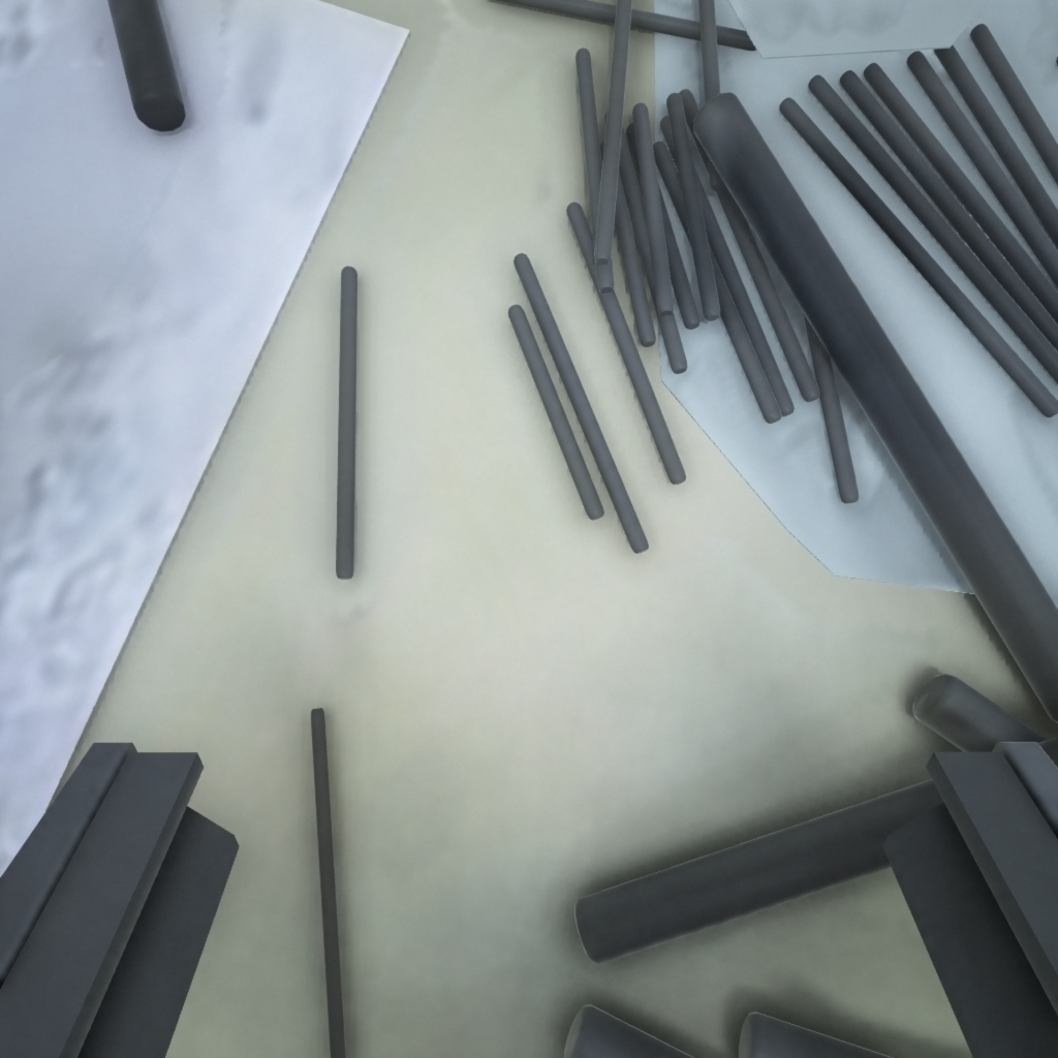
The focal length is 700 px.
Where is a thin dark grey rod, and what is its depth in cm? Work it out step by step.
Location: (348, 378)
Opposite edges: (344, 579), (349, 266)
Size in the image = √((349 - 344)² + (579 - 266)²) = 313 px
Actual size ≈ 7.1 cm
Distance = focal length × actual size / size in the image = 700 × 7.1 / 313 = 15.9 cm
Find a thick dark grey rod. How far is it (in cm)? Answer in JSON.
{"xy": [785, 219], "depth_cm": 14.7}
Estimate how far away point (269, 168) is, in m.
0.166
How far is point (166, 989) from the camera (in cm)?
7.2
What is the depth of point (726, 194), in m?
0.160
